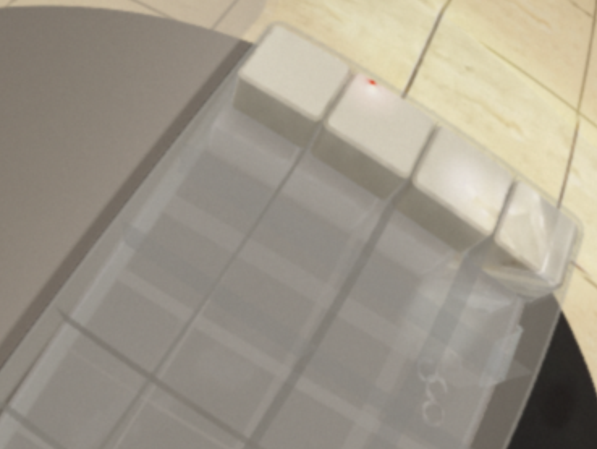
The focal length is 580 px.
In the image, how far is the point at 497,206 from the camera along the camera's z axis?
0.307 meters

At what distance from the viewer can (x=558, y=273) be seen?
0.303 metres

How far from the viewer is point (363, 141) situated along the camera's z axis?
30.0cm

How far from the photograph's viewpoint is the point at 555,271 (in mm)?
302

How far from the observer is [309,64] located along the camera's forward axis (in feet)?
1.022

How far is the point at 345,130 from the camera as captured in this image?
0.300m

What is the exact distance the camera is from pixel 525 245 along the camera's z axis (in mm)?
303

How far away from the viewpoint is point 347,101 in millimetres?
308

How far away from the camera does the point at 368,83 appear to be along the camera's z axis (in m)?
0.316
